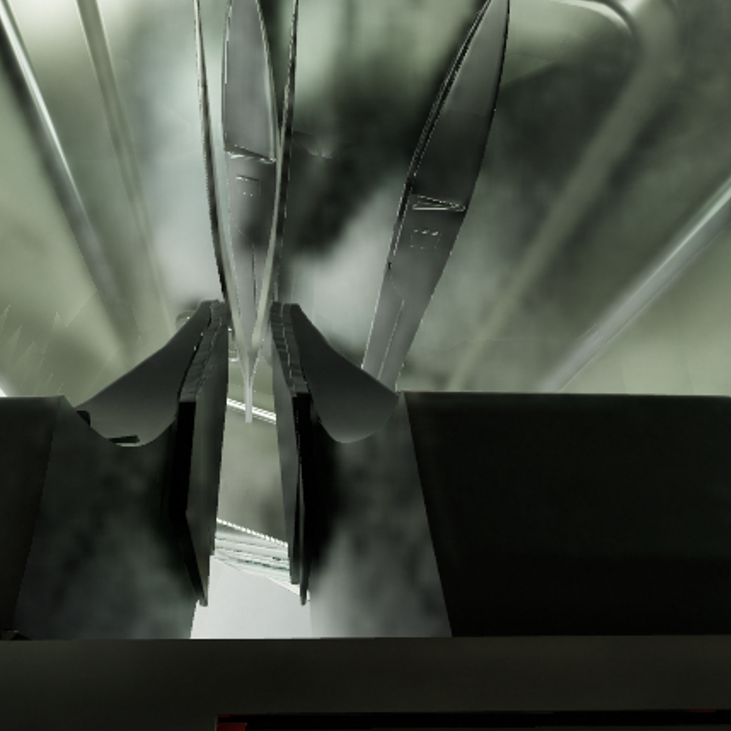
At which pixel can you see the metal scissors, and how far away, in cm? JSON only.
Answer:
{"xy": [454, 133], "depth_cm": 9.8}

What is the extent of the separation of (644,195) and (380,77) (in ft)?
0.161

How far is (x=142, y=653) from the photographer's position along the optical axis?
0.092 ft

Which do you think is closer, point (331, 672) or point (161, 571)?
point (331, 672)

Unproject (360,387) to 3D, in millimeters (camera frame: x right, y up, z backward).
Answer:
(-1, -2, -92)

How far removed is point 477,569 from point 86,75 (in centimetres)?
11.9

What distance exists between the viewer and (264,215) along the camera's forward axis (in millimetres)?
124

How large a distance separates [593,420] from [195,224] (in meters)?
0.122

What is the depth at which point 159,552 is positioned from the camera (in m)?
0.078

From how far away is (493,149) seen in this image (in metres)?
0.105

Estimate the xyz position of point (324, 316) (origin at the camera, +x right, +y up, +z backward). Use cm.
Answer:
(-1.2, 1.4, -16.6)

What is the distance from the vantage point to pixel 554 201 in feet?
0.372

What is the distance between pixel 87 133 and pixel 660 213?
0.114m

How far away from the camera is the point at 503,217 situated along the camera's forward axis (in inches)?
4.69

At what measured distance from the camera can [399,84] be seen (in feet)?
0.315

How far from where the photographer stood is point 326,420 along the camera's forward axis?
0.078 metres

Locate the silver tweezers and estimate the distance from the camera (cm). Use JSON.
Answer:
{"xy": [232, 314], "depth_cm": 13.0}

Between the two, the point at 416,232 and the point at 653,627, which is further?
the point at 416,232

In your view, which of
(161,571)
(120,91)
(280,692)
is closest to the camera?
(280,692)
